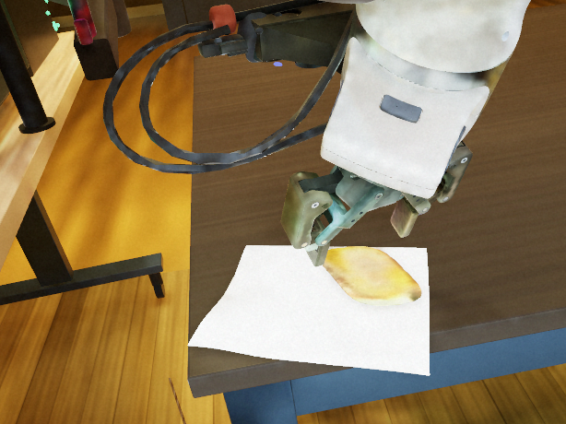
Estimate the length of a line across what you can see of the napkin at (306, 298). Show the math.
True size ≈ 18.3 cm
Edges: (226, 290), (429, 312)
Size in pixels = √((429 - 226)² + (312 - 290)²) = 204 px
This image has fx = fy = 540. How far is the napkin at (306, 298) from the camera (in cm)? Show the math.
Depth = focal length × true size / size in pixels = 540 × 18.3 / 204 = 48.4 cm
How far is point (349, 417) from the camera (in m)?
1.28
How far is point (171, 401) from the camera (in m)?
1.38
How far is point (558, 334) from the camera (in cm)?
50.1
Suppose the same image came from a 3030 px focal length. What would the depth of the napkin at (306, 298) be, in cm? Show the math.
Depth = focal length × true size / size in pixels = 3030 × 18.3 / 204 = 271.8 cm
